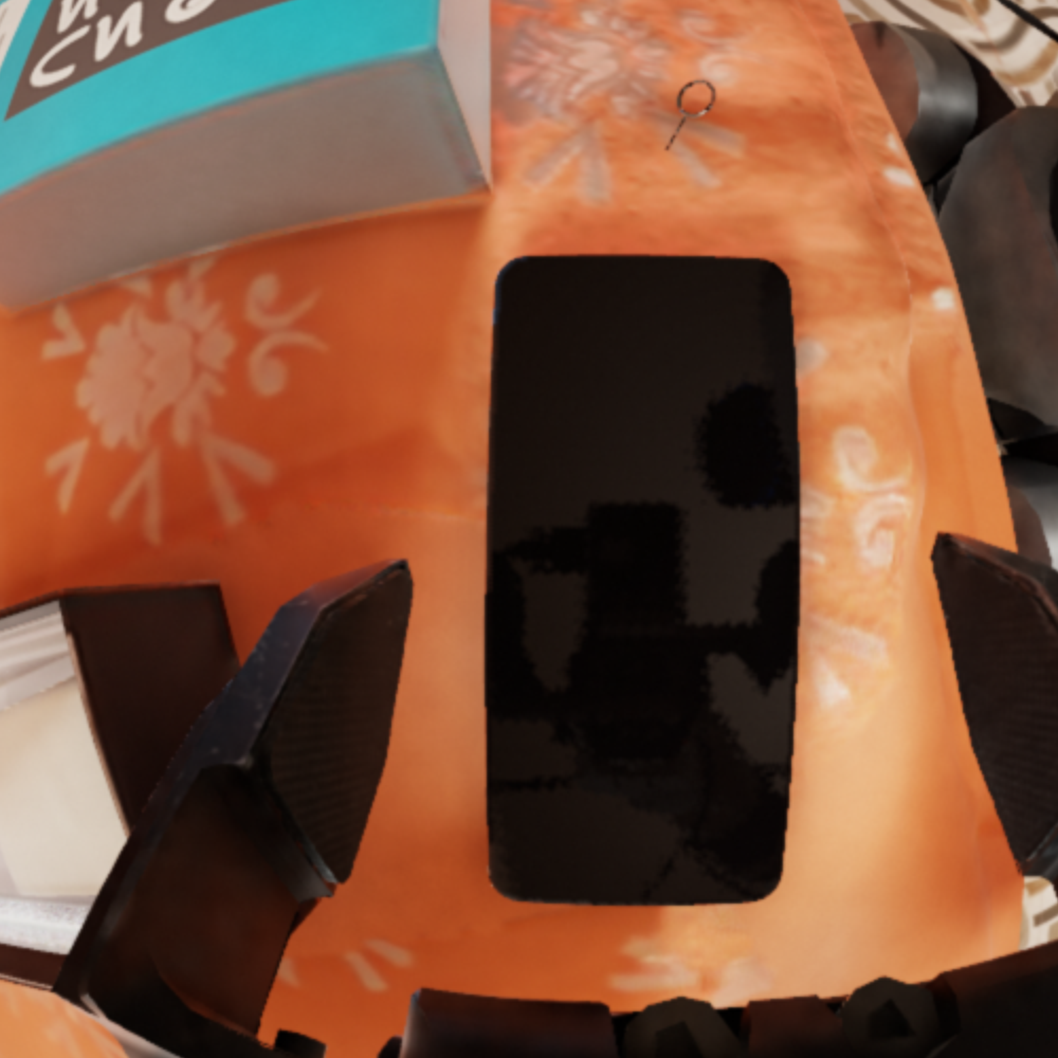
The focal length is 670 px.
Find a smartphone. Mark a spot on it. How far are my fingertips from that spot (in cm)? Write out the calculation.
Where the fingertips would meet: pixel (674, 565), depth ≈ 10.3 cm
Smartphone: pixel (686, 705), depth ≈ 14.5 cm
Ahead = object depth - fingertip depth = 14.5 - 10.3 = 4.2 cm
Right of the fingertips ≈ 0.9 cm
Down from the fingertips ≈ 3.7 cm
Straight-line distance = √(ahead² + right² + down²) = √(4.2² + 0.9² + 3.7²) = 5.7 cm
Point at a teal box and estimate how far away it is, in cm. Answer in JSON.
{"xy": [197, 28], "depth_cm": 11.0}
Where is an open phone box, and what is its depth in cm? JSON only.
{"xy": [128, 671], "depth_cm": 11.5}
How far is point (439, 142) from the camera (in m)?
0.14
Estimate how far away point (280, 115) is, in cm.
11.6
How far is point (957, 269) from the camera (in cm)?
24.5
